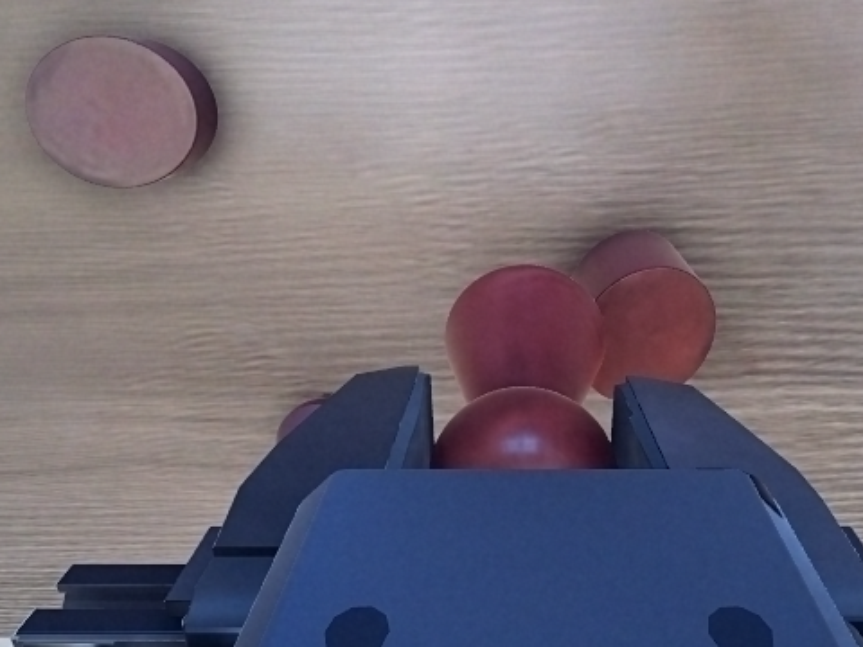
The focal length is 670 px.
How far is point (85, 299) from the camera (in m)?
0.22
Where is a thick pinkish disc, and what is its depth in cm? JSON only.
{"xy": [103, 114], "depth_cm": 18.5}
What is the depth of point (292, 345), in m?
0.23
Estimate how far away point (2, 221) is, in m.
0.21
